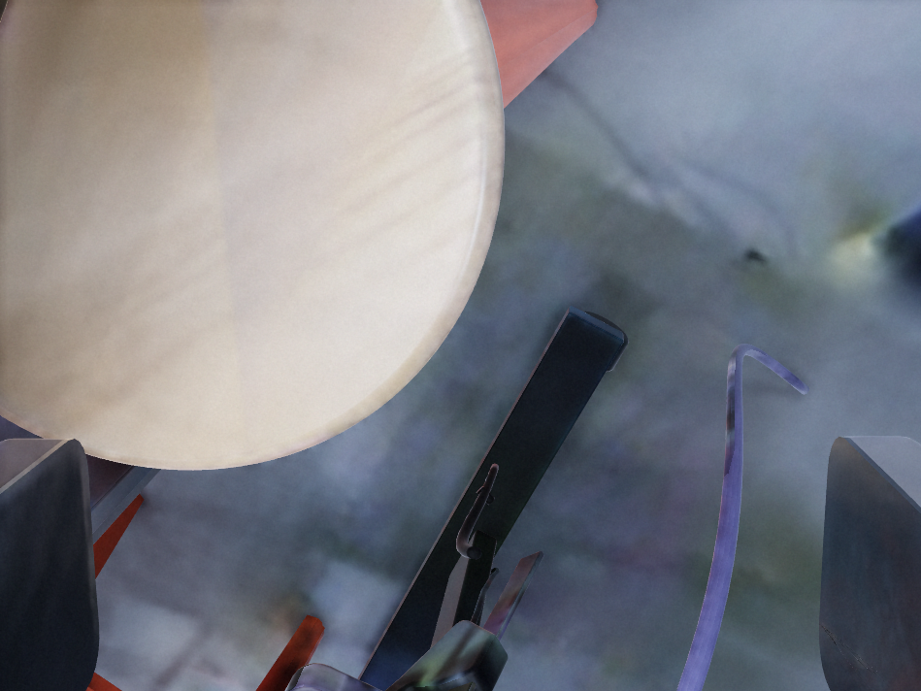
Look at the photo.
**How far off is pixel (x=103, y=159) from the fingertips in each gripper direction? Use centimeters.**
Move 17.4 centimeters to the left, 2.3 centimeters up and 41.2 centimeters forward.

**What lateral correction lines the TCP up with pixel (x=430, y=77)? Use centimeters.**
2.5 centimeters to the left or so.

**how much do i slide the jaws over and up or down so they're lined up on pixel (x=204, y=166)
Use centimeters.**
Shift 12.8 centimeters to the left and 2.0 centimeters up.

